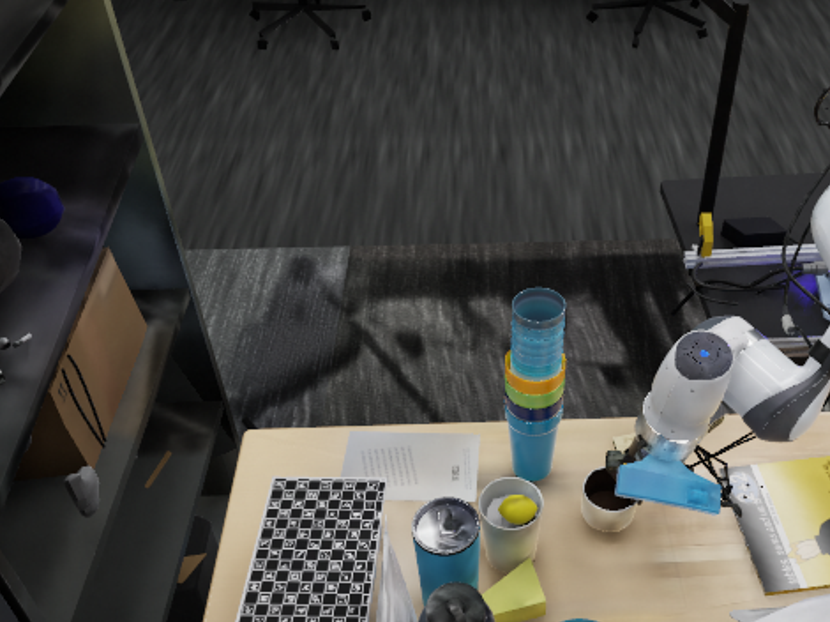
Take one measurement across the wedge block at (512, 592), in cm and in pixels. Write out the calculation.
True size ~ 6.2 cm
Opposite edges: (506, 576), (522, 620)
Size in pixels = sqrt((522 - 506)**2 + (620 - 576)**2) = 47 px
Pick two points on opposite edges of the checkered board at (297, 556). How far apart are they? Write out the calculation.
True size ~ 16.3 cm
Opposite edges: (254, 550), (374, 567)
Size in pixels = sqrt((374 - 254)**2 + (567 - 550)**2) = 121 px
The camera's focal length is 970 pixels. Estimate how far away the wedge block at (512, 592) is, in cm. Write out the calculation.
Distance = focal length * true size / size in pixels = 970 * 6.2 / 47 = 128.0 cm
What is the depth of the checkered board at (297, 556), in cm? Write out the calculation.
Distance = focal length * true size / size in pixels = 970 * 16.3 / 121 = 130.7 cm
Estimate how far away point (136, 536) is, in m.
2.149
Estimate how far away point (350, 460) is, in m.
1.539
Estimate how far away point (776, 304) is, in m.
1.807
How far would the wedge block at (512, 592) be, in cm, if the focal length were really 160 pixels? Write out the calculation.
Distance = focal length * true size / size in pixels = 160 * 6.2 / 47 = 21.1 cm
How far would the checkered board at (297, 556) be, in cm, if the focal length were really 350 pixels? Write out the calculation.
Distance = focal length * true size / size in pixels = 350 * 16.3 / 121 = 47.1 cm
